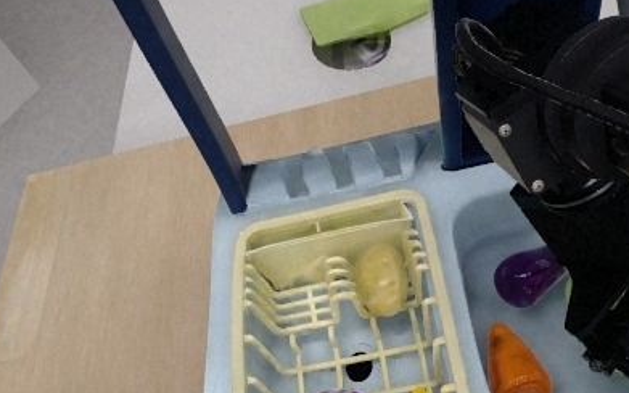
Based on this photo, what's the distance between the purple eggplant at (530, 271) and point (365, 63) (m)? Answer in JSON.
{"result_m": 0.35}
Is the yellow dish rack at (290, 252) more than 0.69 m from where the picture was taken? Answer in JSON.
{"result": false}
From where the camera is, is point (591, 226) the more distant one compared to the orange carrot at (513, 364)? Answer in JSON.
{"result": false}
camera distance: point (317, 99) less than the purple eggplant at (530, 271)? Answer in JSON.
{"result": false}
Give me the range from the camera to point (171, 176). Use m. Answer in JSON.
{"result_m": 0.60}
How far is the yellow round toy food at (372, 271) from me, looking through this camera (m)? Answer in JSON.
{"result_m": 0.36}
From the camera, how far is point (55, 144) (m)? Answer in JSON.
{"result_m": 1.76}
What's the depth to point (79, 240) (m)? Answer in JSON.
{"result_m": 0.57}
